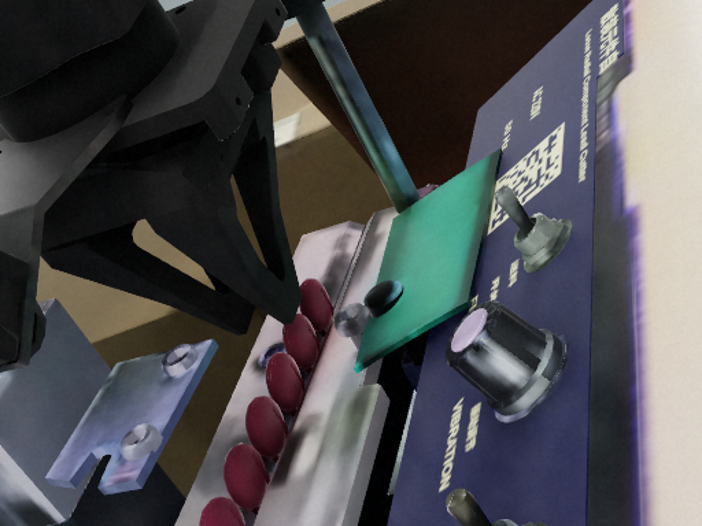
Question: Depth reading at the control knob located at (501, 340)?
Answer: 23.0 centimeters

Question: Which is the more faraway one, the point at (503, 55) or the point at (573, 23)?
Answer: The point at (503, 55)

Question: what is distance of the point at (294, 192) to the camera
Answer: 103.3 centimeters

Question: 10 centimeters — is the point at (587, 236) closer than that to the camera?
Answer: Nope

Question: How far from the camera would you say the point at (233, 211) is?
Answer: 28.8 centimeters

